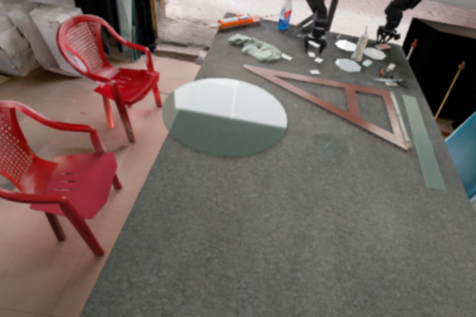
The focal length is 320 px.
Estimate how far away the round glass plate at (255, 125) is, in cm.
137.8
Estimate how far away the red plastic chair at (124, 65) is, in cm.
219.9
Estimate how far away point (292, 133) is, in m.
1.386
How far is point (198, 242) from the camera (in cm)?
96.6
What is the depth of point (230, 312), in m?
0.843
